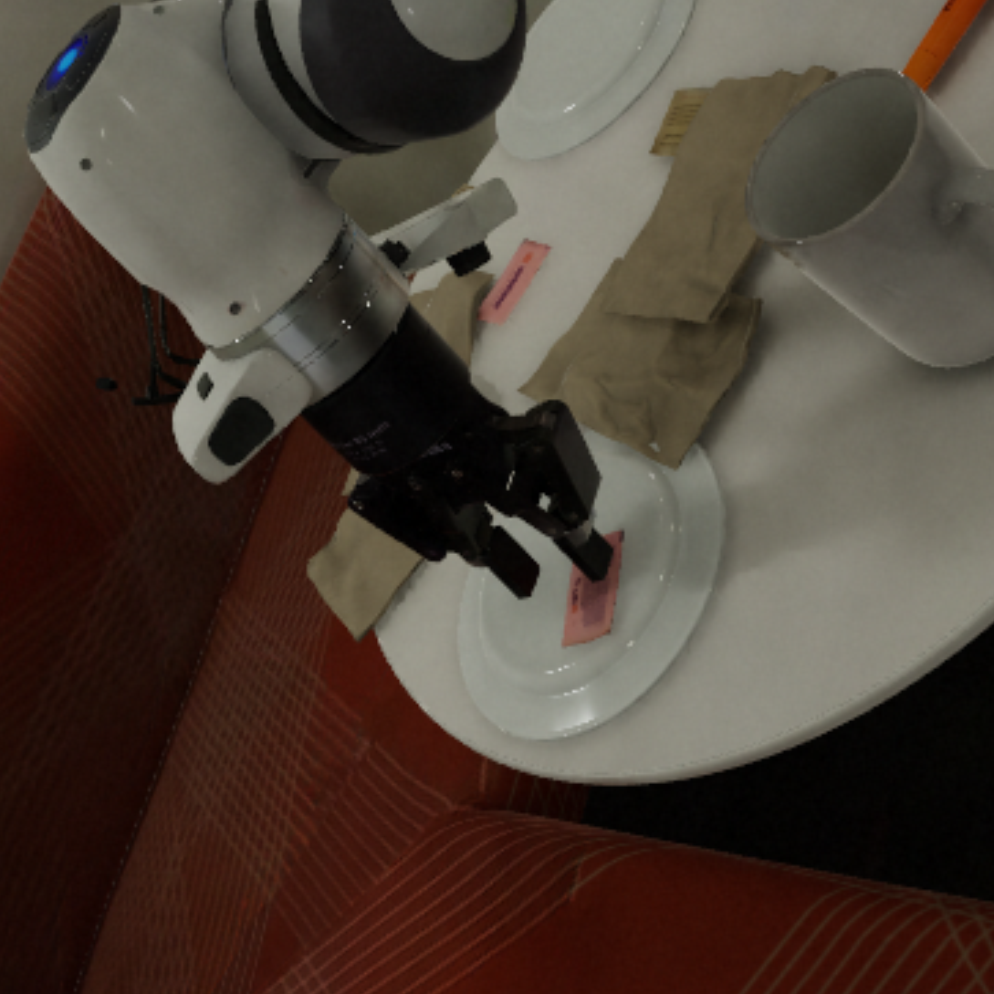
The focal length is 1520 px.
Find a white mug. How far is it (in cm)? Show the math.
Position in the image: (981, 275)
Edge pixels: (840, 301), (968, 146)
Size in pixels = sqrt((968 - 840)^2 + (301 - 146)^2) = 201 px
True size: about 8.4 cm
Depth = focal length * true size / size in pixels = 1520 * 8.4 / 201 = 63.5 cm
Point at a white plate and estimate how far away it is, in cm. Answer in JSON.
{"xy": [565, 67], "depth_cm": 108.4}
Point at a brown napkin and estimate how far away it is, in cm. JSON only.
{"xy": [650, 376], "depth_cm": 85.9}
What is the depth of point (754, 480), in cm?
77.8
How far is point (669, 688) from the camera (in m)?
0.754
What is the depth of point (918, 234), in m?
0.639
